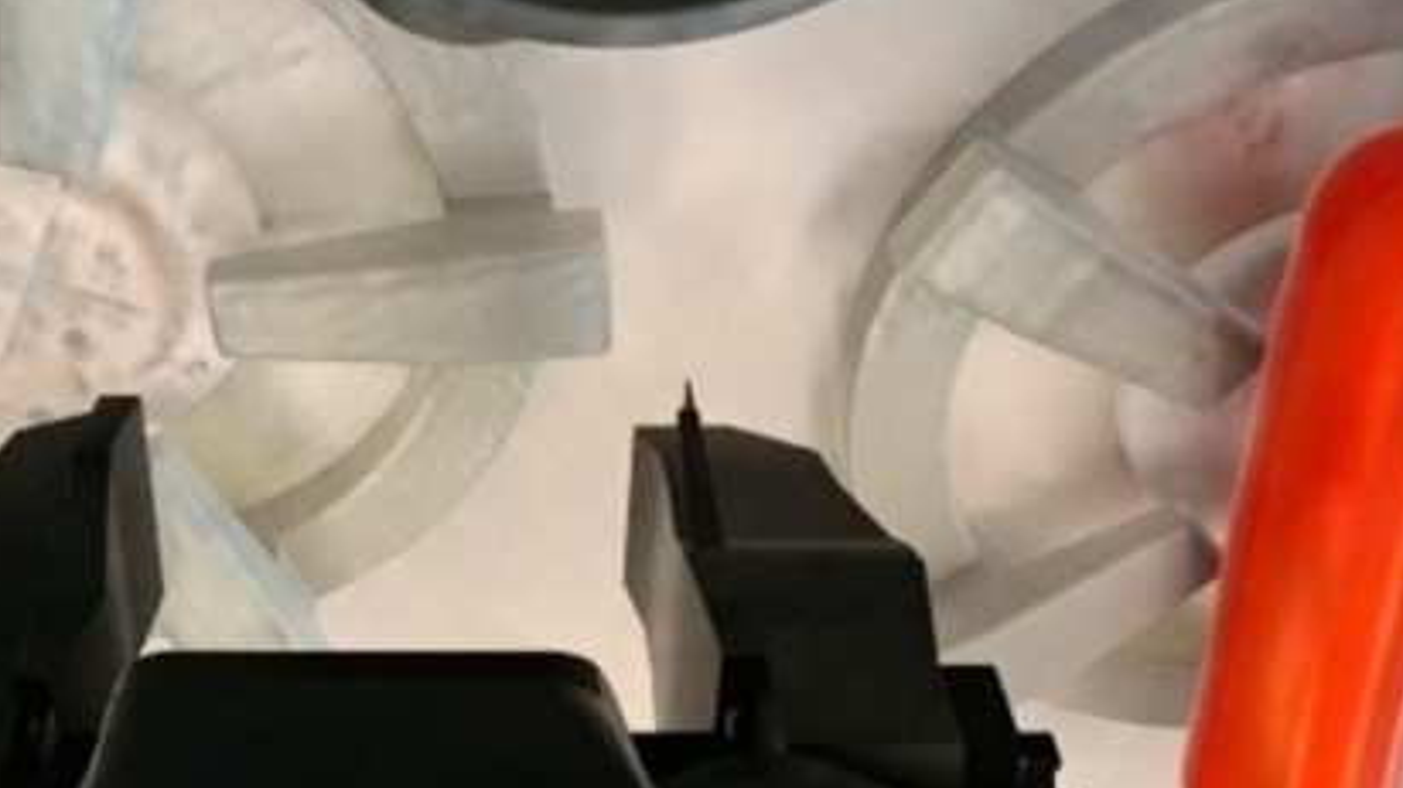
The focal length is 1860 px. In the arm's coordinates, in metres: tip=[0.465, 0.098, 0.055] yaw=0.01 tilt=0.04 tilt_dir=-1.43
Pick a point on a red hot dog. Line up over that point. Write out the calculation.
Red hot dog: pixel (1302, 765)
Spot straight below the gripper: (410, 112)
Offset right in the picture ≈ 0.113 m
Offset up in the picture ≈ -0.070 m
Picture right, in the arm's axes = (cos(yaw), sin(yaw)) = (cos(0.01), sin(0.01)) = (1.000, 0.010)
Picture up, in the arm's axes = (-sin(yaw), cos(yaw)) = (-0.010, 1.000)
Move = offset right · picture right + offset up · picture up = 0.113 · (1.000, 0.010) + (-0.070) · (-0.010, 1.000) = (0.114, -0.069) m
Target = tip + move = (0.465, 0.098) + (0.114, -0.069) = (0.579, 0.029) m
Length of the move = √(0.114² + (-0.069)²) = 0.133 m
Lined up before moving (within 0.02 m)? 0.133 ≥ 0.02, so no
